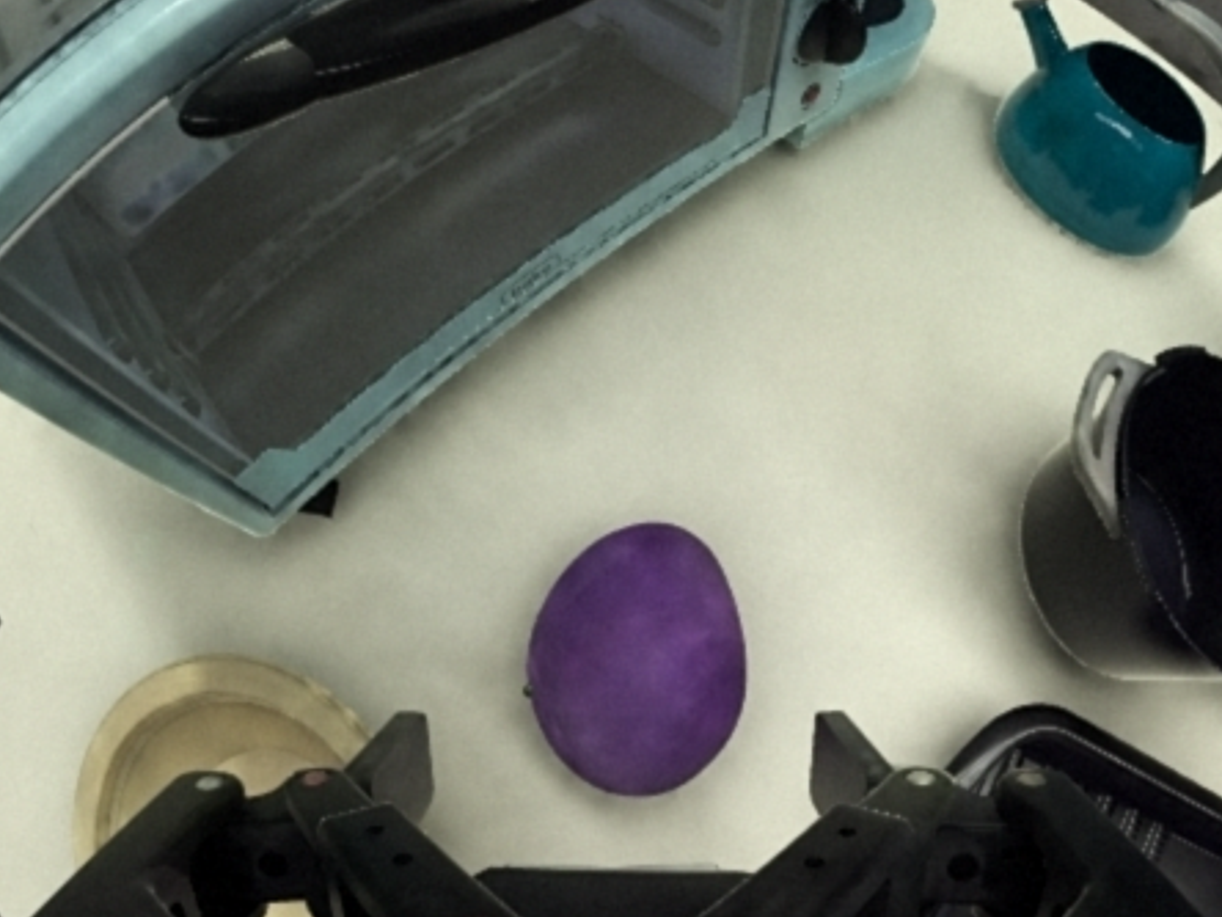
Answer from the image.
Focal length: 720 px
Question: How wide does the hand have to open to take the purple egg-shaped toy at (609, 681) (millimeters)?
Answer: Close to 66mm.

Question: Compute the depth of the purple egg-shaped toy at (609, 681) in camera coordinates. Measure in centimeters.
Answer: Its depth is about 19.4cm.

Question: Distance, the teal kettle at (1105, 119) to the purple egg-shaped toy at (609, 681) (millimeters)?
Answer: That's roughly 337mm.

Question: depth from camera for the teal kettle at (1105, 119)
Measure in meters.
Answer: It's roughly 0.246m from the lens.

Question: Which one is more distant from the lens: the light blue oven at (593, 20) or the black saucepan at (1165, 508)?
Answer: I think the black saucepan.

